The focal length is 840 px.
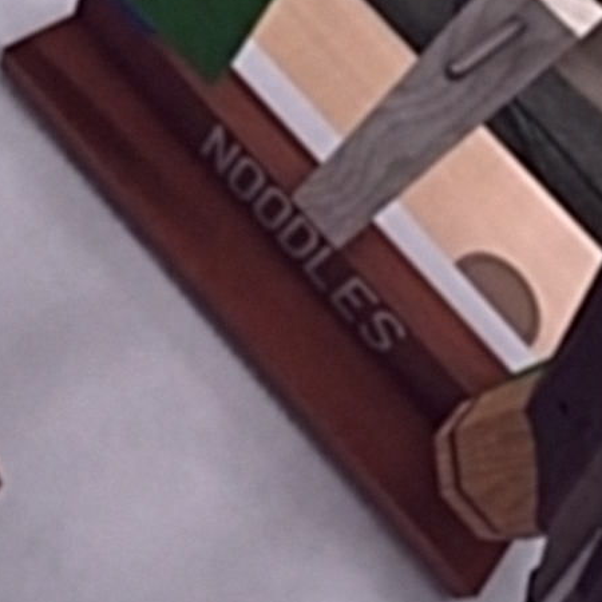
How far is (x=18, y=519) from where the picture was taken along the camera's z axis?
0.28 meters

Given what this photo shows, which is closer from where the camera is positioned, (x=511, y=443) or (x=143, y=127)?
(x=511, y=443)

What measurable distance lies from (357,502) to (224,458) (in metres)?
0.05

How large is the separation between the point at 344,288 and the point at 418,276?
0.159ft

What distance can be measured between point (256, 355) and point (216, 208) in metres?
0.06

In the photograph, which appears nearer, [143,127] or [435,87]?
[435,87]

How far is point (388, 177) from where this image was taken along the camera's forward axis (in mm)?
275

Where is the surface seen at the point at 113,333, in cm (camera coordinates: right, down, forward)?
(-7.0, 1.1, 31.4)

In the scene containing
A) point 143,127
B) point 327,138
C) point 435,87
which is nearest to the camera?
point 435,87

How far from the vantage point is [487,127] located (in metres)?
1.38

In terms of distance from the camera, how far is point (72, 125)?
1.038 feet

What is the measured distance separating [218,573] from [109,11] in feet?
0.69

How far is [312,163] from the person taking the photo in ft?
1.18

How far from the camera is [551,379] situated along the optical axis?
0.13 m

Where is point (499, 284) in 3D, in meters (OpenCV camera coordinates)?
(0.097, -0.010, 0.428)

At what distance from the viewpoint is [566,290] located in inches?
17.63

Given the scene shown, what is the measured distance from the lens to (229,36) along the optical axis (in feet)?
0.84

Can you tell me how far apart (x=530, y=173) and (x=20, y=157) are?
1176 mm

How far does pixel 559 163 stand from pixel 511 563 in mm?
1171

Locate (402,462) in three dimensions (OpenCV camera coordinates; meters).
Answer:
(0.036, 0.057, 0.328)

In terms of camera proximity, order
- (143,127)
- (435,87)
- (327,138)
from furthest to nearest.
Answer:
(327,138)
(143,127)
(435,87)

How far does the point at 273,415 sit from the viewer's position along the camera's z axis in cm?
33.0
